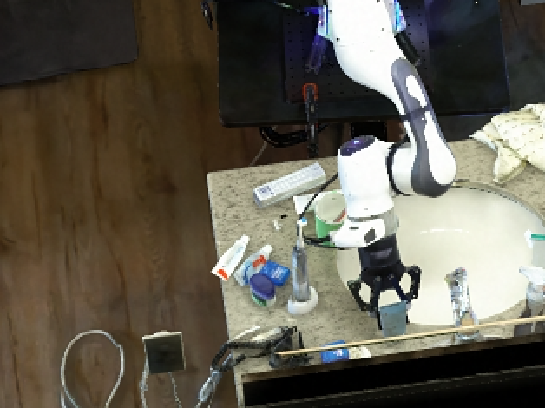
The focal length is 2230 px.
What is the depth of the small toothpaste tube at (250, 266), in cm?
446.0
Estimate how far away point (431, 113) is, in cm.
407.0
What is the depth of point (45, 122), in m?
5.64
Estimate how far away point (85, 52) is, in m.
5.77
